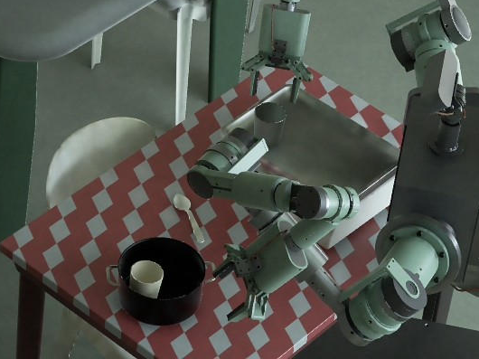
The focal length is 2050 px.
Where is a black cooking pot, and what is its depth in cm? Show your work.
Pixel: (157, 312)
Edges: (123, 251), (196, 309)
Size in the image = sqrt((196 - 123)^2 + (309 - 251)^2) = 93 px
Real size ≈ 18.8 cm
Distance = focal length * real size / size in the image = 2050 * 18.8 / 93 = 414.4 cm
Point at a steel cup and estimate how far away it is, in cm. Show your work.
Pixel: (271, 118)
Edges: (254, 120), (282, 127)
Size in the image = sqrt((282 - 254)^2 + (127 - 120)^2) = 29 px
Real size ≈ 6.2 cm
Distance = focal length * real size / size in the image = 2050 * 6.2 / 29 = 438.3 cm
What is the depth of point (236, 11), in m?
5.58
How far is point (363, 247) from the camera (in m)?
4.28
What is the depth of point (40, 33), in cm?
474.5
